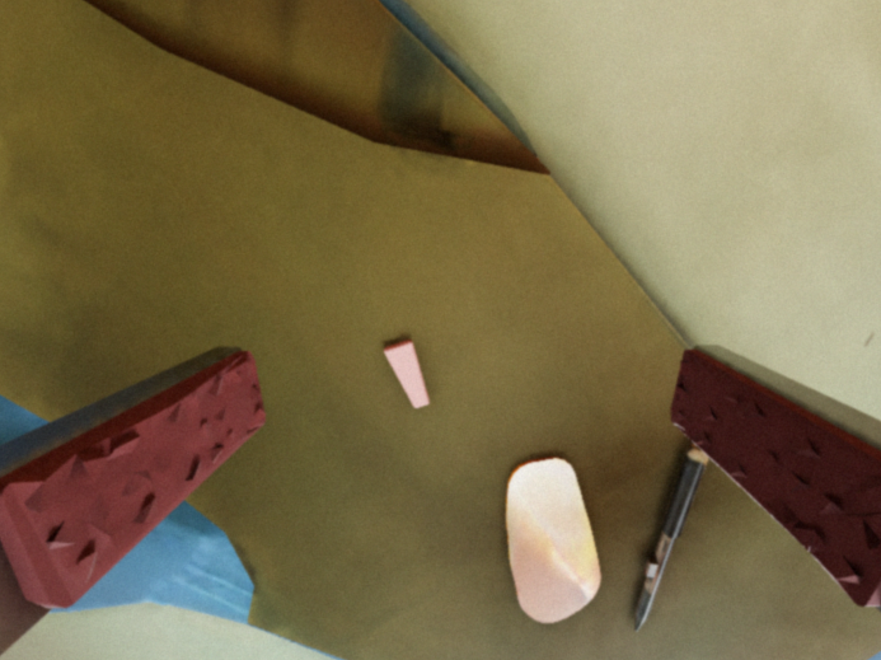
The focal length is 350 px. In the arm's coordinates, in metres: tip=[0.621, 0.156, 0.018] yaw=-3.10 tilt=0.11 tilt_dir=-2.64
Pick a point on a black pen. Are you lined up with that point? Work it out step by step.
Black pen: pixel (687, 482)
Where the gripper would land: (452, 309)
Gap right in the picture ≈ 0.138 m
Gap up in the picture ≈ -0.107 m
Picture right, in the arm's axes = (cos(yaw), sin(yaw)) = (cos(-3.10), sin(-3.10)) = (-0.999, -0.042)
Picture up, in the arm's axes = (-sin(yaw), cos(yaw)) = (0.042, -0.999)
Move = gap right × picture right + gap up × picture up = 0.138 × (-0.999, -0.042) + (-0.107) × (0.042, -0.999) = (-0.142, 0.101) m
Goal = tip + move = (0.621, 0.156) + (-0.142, 0.101) = (0.479, 0.257) m
Length of the move = √((-0.142)² + 0.101²) = 0.174 m
Lined up (within 0.02 m)? 0.174 ≥ 0.02, so no
